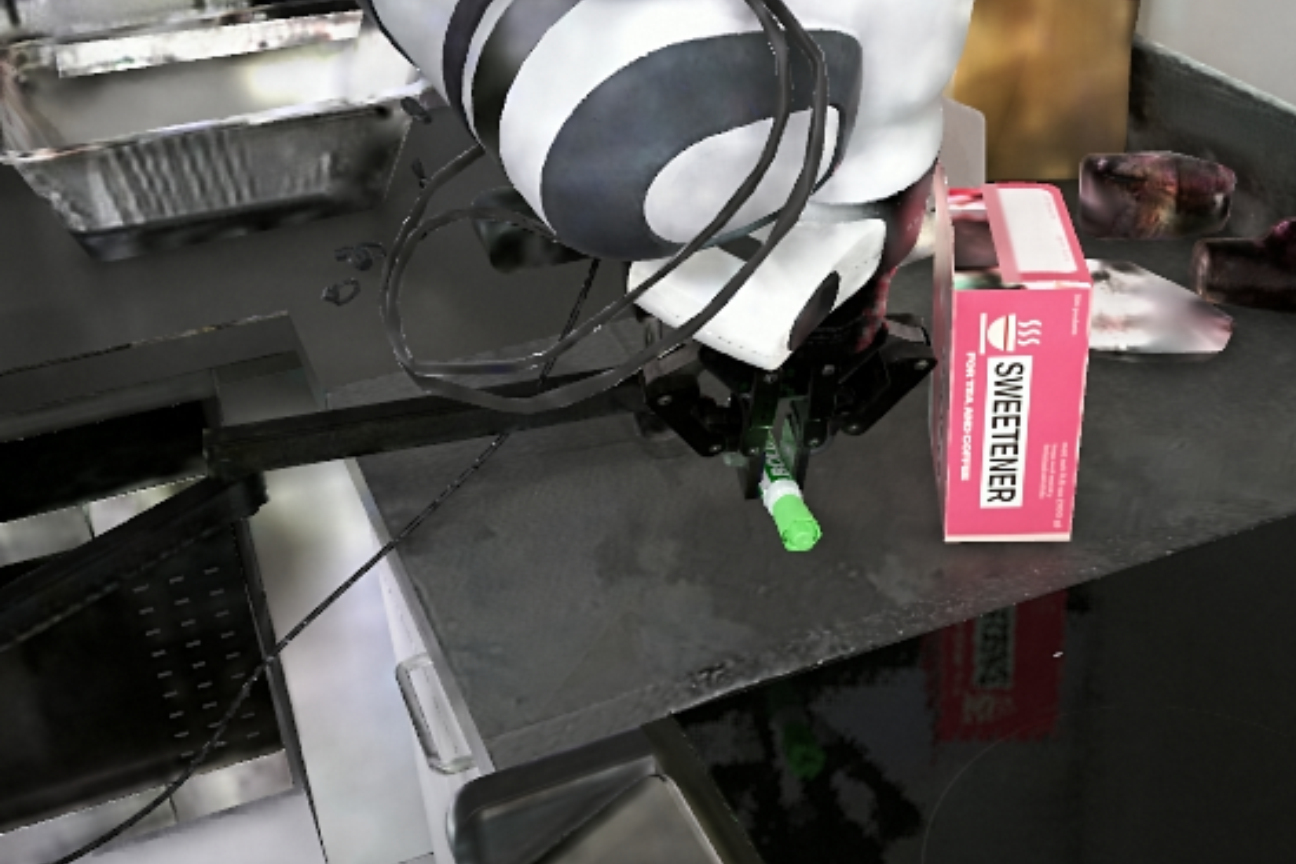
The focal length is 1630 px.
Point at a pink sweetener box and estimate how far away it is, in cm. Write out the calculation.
Position in the image: (1023, 464)
Edges: (1006, 541), (1014, 183)
Apparent size = sqrt((1014 - 1006)^2 + (541 - 183)^2) = 358 px
Actual size: about 19.0 cm
Depth = focal length * actual size / apparent size = 1630 * 19.0 / 358 = 86.5 cm
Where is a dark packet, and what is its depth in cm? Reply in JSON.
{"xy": [1283, 264], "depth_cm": 103.1}
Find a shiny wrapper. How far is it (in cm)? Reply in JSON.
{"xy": [1155, 330], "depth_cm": 101.8}
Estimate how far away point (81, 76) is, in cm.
133.2
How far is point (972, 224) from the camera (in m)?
0.87
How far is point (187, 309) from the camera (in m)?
1.12
